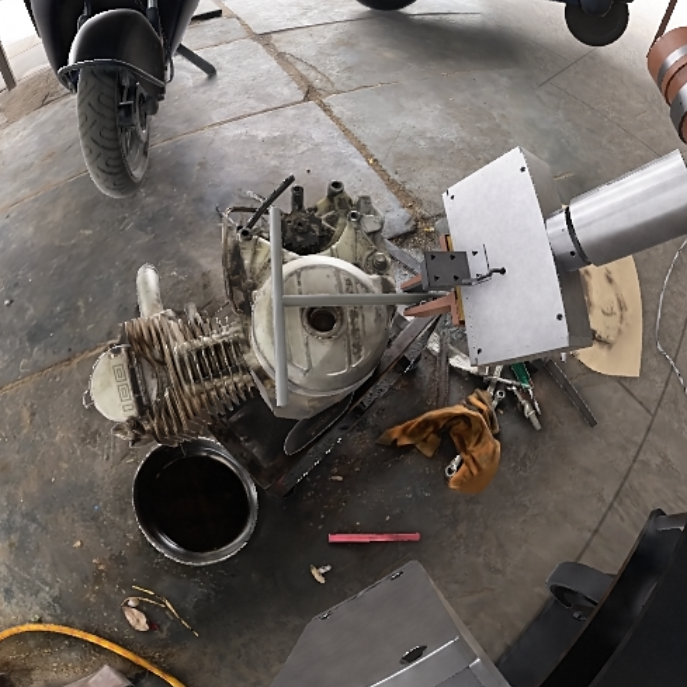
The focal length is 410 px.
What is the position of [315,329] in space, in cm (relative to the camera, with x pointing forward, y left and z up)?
(37.6, 2.5, 1.3)

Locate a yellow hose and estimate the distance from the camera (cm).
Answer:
(152, 666), 54.6 cm

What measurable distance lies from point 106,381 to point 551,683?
0.654 m

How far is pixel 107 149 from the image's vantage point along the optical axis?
72.2 centimetres

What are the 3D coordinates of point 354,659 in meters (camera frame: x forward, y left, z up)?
(0.067, -0.004, -0.064)

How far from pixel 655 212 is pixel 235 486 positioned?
2.346 ft

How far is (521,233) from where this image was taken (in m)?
0.259

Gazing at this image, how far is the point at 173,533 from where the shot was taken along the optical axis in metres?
0.652

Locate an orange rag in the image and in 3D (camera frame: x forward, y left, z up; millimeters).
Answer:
(475,450), at (756, -255, -206)

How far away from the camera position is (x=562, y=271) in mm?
245

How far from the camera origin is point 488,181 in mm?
281

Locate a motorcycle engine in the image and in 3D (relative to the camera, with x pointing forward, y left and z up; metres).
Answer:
[138, 378], at (0.407, 0.219, -0.041)

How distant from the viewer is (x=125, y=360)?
40.6 centimetres

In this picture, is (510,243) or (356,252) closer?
(510,243)

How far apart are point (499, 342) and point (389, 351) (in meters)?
0.309

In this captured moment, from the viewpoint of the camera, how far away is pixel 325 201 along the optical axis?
511mm

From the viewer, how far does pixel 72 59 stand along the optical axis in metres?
0.574

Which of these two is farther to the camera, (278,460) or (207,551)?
(207,551)

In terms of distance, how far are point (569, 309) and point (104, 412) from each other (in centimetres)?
44.5

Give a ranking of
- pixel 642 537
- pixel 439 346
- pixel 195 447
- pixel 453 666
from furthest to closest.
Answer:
pixel 439 346, pixel 195 447, pixel 642 537, pixel 453 666
